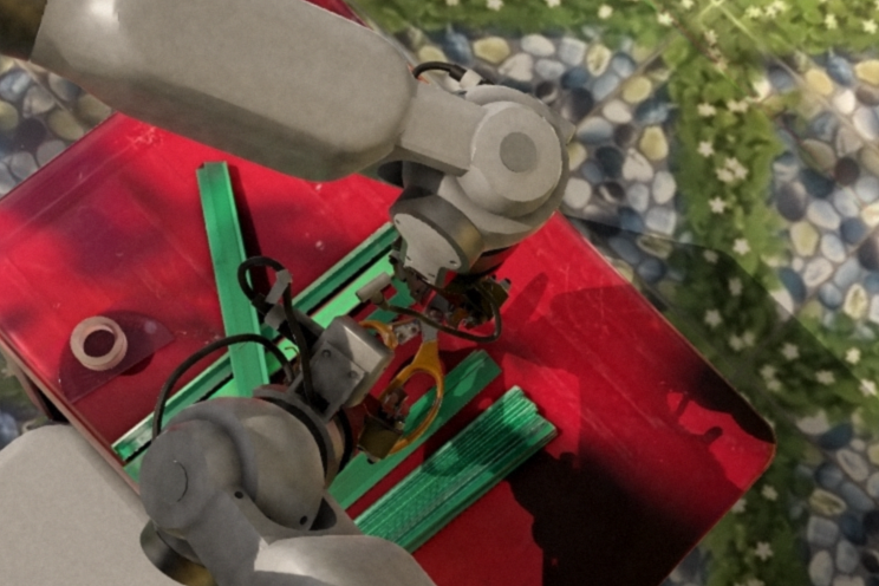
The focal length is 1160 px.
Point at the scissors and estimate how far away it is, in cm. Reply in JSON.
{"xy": [416, 327], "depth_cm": 94.9}
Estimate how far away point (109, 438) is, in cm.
94.7
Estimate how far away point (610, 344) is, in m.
1.02
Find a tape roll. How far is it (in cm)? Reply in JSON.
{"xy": [85, 330], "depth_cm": 95.0}
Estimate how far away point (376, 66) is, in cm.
59.9
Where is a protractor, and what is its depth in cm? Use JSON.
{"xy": [142, 332], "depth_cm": 97.0}
